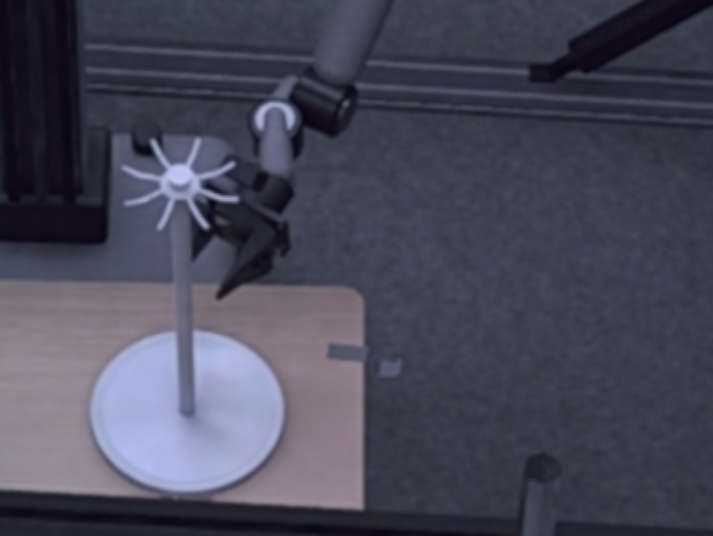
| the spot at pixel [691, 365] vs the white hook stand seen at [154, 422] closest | the white hook stand seen at [154, 422] |
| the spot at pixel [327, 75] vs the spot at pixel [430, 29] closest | the spot at pixel [327, 75] |
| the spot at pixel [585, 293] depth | 5.33 m |
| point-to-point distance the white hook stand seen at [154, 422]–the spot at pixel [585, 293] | 1.04 m |
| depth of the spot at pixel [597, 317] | 5.31 m |
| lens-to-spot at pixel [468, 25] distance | 5.59 m |
